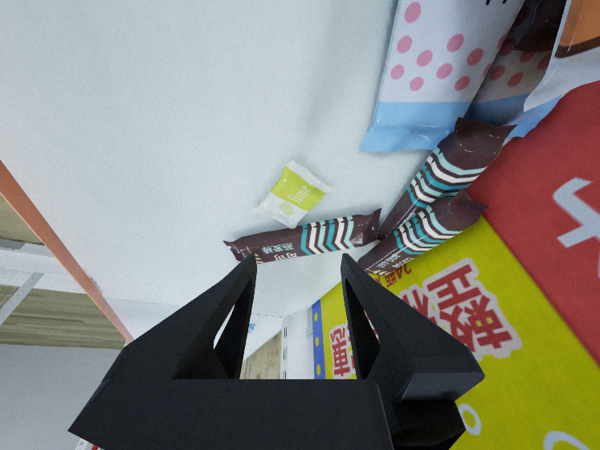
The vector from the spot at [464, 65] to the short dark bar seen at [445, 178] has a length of 0.06m.
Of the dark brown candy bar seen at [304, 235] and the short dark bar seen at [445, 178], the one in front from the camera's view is the short dark bar.
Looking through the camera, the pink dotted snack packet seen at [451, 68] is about 0.09m away.
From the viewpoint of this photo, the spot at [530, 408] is 0.10m away.
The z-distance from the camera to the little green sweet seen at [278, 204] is 0.16m.
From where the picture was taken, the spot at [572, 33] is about 0.06m away.
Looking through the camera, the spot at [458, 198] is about 0.13m away.
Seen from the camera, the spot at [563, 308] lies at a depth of 0.10m.
